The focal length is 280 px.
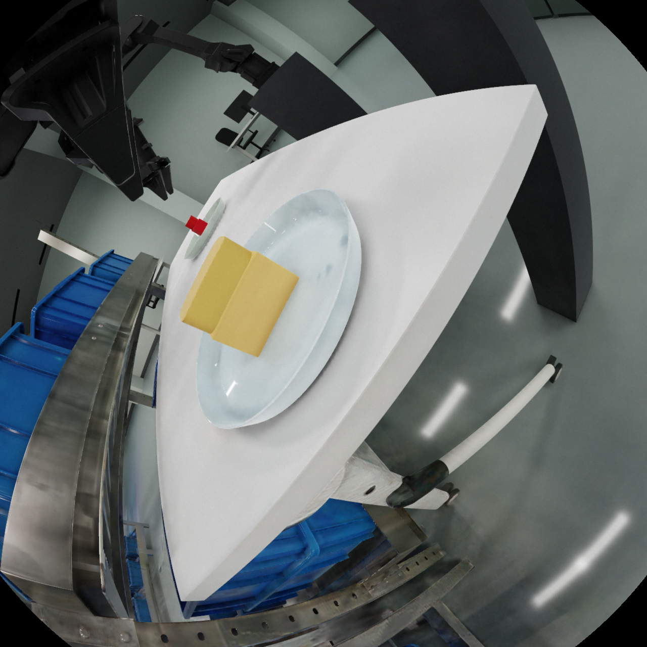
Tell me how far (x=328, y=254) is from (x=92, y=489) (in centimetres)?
33.7

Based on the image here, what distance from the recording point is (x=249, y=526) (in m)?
0.133

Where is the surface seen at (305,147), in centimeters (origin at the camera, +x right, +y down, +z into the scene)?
(-2.6, -24.8, 34.6)

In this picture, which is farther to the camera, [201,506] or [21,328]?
[21,328]

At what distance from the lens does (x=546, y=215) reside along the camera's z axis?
0.346 m

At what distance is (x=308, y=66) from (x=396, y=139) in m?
0.560

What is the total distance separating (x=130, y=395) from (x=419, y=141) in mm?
1811

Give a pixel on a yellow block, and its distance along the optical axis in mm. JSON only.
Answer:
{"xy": [256, 293], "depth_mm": 176}

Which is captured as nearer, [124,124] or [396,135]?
[124,124]

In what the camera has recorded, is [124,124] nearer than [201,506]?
Yes

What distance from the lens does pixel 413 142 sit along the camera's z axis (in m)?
0.162

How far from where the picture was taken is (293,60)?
17.83 inches

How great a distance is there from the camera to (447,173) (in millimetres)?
128

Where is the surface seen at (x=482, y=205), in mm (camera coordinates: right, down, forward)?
(73, -54, 108)

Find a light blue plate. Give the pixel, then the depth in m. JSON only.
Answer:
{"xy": [327, 269], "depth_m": 0.168}

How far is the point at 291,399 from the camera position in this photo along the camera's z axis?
135mm

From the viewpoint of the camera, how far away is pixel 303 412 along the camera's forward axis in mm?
140

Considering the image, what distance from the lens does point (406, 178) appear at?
15.3cm

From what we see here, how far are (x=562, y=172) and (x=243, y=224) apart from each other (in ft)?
1.557

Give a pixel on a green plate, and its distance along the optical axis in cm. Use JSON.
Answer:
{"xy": [190, 255], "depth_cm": 61.0}
